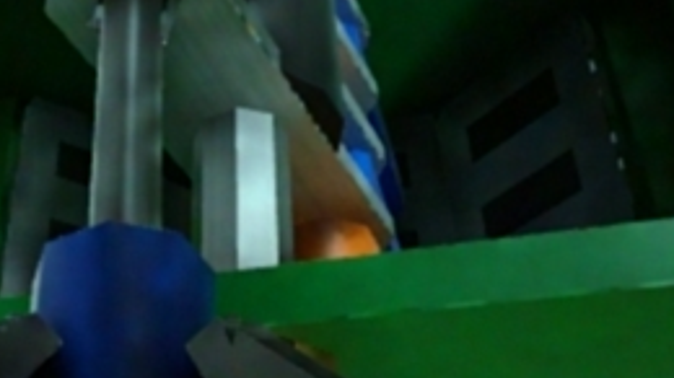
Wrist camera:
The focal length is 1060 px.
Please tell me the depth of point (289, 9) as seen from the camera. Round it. Around 0.14 metres
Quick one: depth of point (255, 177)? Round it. Around 0.13 metres
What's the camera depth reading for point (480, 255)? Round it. Around 0.12 metres
